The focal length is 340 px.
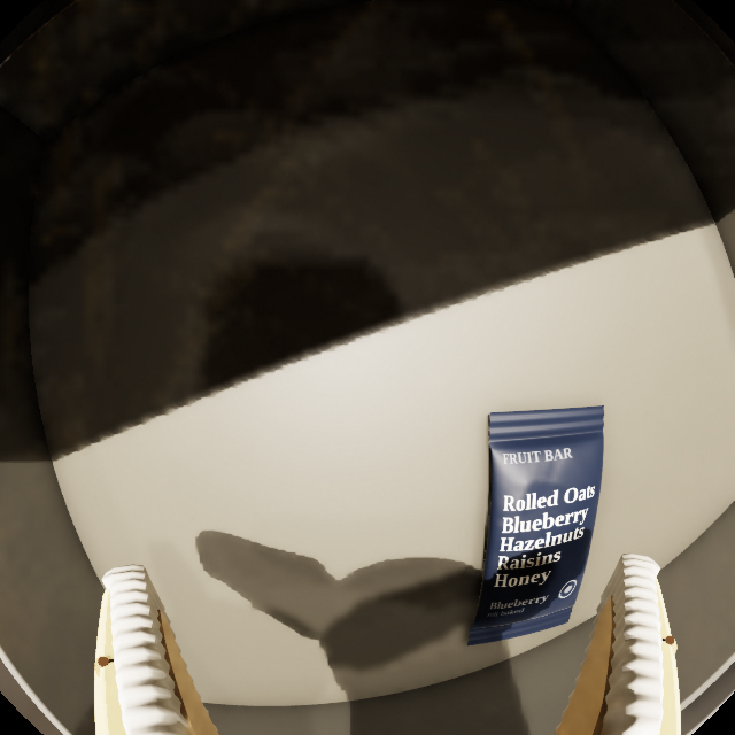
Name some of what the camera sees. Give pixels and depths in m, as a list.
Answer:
- blueberry fruit bar (526, 594): 0.120 m

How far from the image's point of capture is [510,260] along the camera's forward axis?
0.460 feet

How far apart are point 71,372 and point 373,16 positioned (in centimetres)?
30.5

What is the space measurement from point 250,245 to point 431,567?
0.557 feet

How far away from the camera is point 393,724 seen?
0.355 ft

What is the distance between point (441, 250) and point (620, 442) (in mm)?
133

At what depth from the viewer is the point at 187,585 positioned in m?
0.135

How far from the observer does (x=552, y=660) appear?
4.59 inches

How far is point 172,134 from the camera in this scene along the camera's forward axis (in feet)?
0.470

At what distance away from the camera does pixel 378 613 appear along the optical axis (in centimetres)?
13.5

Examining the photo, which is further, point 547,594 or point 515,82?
point 515,82

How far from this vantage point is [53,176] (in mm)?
143

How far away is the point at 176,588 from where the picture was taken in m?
0.135

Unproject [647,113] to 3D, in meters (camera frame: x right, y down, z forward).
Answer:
(0.222, -0.202, 0.145)

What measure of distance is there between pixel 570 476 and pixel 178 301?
19.4cm

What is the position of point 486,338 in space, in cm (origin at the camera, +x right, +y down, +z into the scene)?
(5.1, -1.3, 13.9)
